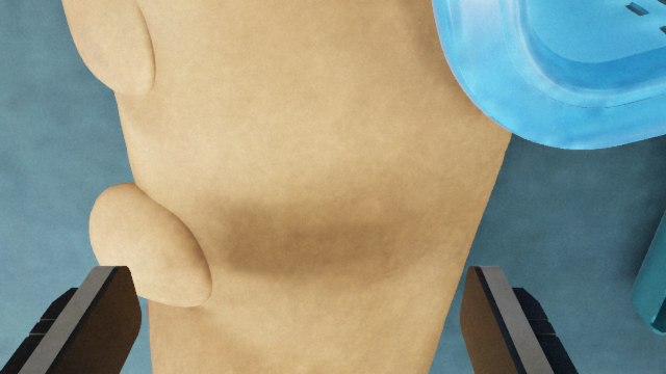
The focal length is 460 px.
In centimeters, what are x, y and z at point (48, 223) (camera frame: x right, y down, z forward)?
(-14.7, 1.9, 23.8)

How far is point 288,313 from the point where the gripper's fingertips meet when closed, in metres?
0.020

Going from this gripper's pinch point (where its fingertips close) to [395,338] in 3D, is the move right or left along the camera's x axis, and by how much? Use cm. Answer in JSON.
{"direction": "right", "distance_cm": 3.1}

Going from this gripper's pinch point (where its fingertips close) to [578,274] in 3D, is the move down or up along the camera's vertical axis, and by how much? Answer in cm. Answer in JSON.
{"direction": "down", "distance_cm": 2.5}

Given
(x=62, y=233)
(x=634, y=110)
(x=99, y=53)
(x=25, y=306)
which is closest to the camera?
(x=634, y=110)

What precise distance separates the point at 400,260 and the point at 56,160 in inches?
6.95

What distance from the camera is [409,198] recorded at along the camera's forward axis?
0.131m

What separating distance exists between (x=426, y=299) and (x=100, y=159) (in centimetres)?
16.5

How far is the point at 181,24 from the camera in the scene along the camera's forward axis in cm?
11.6

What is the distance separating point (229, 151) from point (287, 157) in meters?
0.017

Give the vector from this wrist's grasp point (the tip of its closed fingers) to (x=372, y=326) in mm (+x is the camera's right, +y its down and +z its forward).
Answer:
(21, 21, 26)

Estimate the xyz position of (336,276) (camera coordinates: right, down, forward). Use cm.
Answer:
(0.1, 2.7, 13.6)

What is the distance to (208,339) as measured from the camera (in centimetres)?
15.5

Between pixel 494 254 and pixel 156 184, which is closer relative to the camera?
pixel 156 184

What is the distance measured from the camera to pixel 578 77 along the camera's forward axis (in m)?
0.103

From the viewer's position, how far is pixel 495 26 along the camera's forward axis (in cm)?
9.5

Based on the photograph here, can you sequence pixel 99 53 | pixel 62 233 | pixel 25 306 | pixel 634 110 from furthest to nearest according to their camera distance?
1. pixel 25 306
2. pixel 62 233
3. pixel 99 53
4. pixel 634 110

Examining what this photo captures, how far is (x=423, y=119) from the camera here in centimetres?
12.5

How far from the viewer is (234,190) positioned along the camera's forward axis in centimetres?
13.0

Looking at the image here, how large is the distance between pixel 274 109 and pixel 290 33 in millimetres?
19

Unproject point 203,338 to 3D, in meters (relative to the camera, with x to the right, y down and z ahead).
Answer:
(-0.044, 0.051, 0.156)

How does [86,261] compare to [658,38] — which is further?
[86,261]

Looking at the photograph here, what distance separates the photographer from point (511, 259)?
0.251 metres

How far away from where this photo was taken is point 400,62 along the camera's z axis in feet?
0.394

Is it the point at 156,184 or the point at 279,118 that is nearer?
the point at 279,118

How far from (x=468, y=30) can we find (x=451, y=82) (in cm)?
3.0

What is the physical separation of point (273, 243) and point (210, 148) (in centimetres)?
3.2
